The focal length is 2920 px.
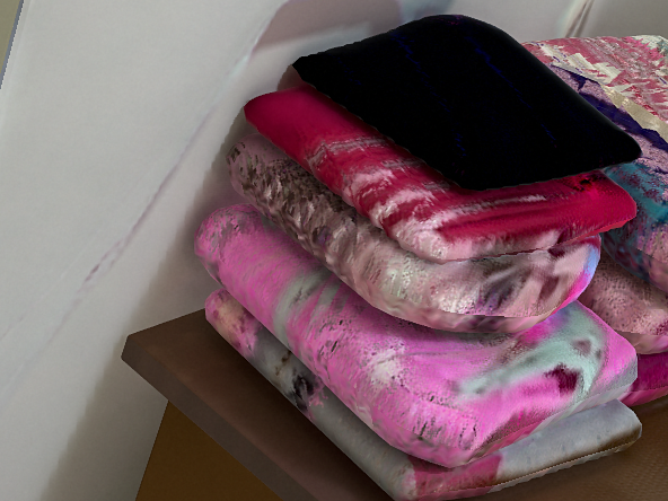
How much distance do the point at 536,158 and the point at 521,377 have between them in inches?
4.43

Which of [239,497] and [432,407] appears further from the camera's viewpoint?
[239,497]

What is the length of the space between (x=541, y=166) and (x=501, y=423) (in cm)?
13.4

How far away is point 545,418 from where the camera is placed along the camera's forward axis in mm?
1495

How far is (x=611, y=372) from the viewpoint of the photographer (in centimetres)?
153.0

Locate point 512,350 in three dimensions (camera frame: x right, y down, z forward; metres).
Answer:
(0.091, 0.051, 1.491)

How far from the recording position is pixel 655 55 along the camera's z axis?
167.4cm

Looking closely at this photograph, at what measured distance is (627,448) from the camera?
1599 millimetres

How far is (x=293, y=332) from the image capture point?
4.913 feet

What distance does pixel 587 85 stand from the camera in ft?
5.308

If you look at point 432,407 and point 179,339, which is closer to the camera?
point 432,407

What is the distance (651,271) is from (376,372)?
17.9 centimetres

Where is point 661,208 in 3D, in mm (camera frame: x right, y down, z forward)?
(174, -22, 1547)

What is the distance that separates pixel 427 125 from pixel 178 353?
0.613 ft

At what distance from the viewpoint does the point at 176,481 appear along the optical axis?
5.255 ft

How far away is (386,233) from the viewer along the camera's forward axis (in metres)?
1.458
